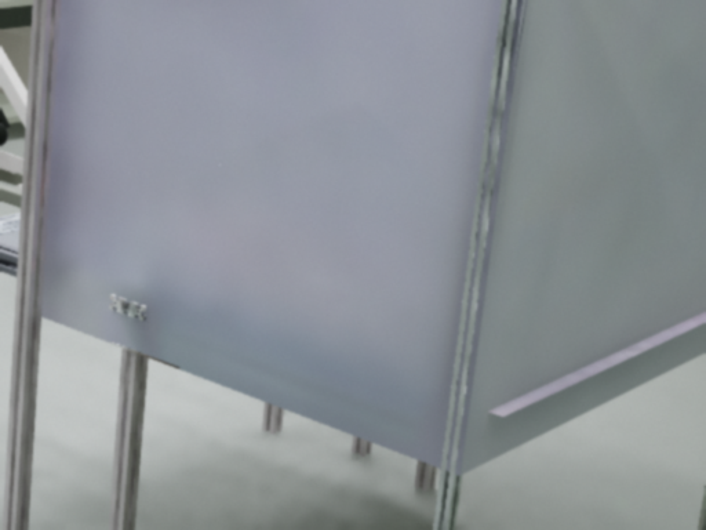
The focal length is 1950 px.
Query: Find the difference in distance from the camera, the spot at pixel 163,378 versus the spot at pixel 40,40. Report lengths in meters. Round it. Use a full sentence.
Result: The spot at pixel 163,378 sits deeper in the scene than the spot at pixel 40,40, by 1.8 m.
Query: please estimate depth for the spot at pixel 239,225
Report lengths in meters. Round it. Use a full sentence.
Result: The distance between the lens and the spot at pixel 239,225 is 3.7 m.
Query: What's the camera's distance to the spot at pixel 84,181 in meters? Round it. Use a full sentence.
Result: The distance from the camera to the spot at pixel 84,181 comes out to 3.9 m.
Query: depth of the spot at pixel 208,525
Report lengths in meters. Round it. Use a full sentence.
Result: From where the picture was taken, the spot at pixel 208,525 is about 4.7 m away.
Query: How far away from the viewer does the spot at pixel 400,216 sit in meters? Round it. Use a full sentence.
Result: The distance between the lens and the spot at pixel 400,216 is 3.5 m.
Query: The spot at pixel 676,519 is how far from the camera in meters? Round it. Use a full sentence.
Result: Along the camera's viewing axis, the spot at pixel 676,519 is 5.1 m out.
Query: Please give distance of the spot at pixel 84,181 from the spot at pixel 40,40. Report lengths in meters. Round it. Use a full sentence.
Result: The estimated distance from the spot at pixel 40,40 to the spot at pixel 84,181 is 0.3 m.
